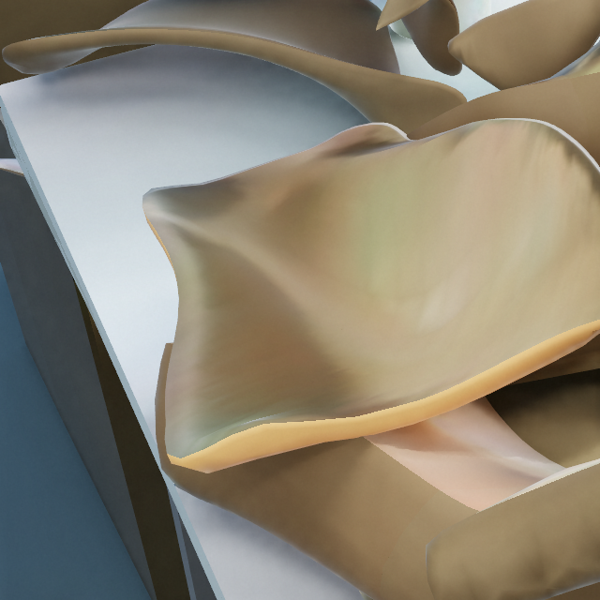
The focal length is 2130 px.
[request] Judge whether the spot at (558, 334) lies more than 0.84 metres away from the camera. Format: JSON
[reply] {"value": true}
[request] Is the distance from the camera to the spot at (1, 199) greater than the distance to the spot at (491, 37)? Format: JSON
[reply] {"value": true}
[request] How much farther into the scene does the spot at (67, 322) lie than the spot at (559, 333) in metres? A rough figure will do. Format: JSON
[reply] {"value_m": 1.0}
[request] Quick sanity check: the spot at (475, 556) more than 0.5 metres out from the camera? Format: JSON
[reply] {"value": true}
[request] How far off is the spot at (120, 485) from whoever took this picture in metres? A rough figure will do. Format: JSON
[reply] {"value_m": 2.3}
